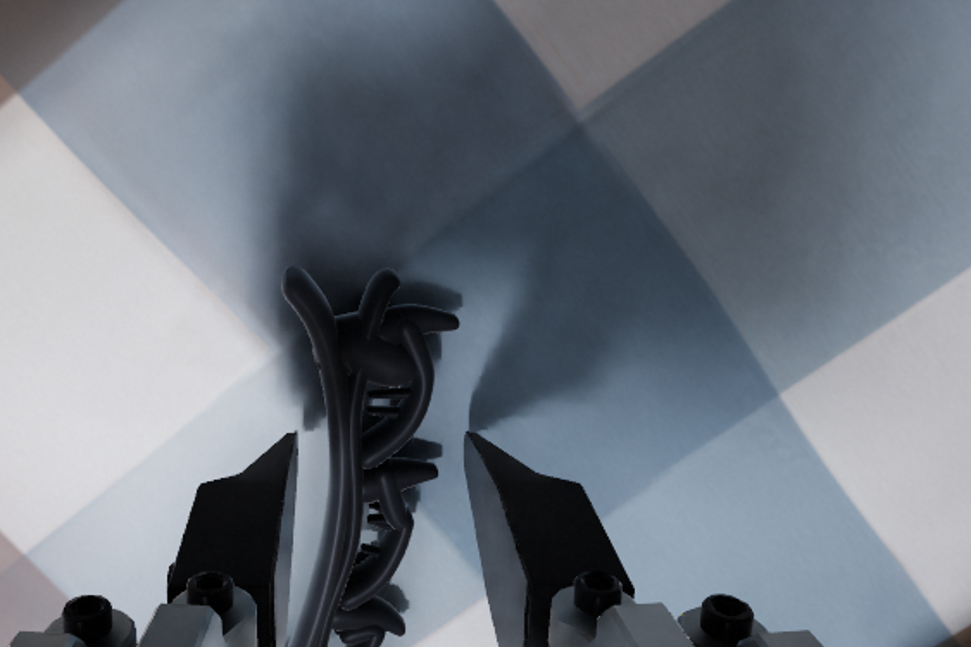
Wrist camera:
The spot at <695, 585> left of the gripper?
nope
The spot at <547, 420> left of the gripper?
nope
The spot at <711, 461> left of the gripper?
nope
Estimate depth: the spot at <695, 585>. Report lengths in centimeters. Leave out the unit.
18.9
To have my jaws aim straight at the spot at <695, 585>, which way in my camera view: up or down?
down
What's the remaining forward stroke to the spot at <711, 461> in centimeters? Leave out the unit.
0.7
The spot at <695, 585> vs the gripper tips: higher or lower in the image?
lower
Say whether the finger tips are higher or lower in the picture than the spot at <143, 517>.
higher
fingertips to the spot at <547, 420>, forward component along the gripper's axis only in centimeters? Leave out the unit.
0.7
